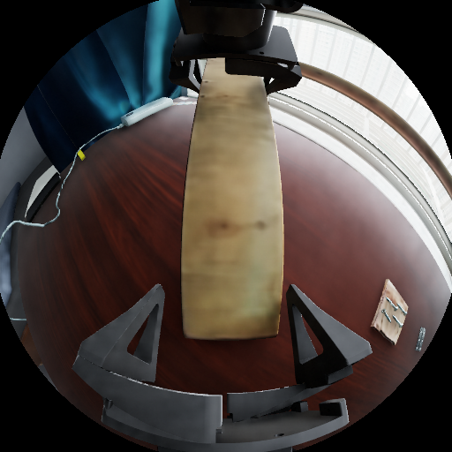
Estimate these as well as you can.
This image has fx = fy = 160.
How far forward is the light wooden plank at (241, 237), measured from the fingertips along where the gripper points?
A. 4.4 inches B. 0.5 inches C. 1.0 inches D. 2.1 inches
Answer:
C.
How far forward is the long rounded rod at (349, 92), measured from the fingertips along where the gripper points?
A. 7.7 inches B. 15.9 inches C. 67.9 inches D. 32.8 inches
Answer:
A.
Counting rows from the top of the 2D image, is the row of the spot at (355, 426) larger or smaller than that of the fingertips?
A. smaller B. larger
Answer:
B.
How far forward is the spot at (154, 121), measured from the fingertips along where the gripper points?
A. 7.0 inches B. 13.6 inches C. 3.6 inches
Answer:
B.
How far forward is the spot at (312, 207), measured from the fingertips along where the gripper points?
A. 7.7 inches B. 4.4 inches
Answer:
B.
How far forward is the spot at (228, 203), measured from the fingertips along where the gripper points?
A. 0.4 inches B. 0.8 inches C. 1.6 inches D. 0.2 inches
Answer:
C.
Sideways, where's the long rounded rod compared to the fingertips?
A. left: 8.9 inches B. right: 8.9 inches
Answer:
B.
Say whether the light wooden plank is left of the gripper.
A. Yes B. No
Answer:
B.
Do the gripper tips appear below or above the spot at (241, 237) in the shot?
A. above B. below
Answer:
B.
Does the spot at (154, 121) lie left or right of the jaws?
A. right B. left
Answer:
B.
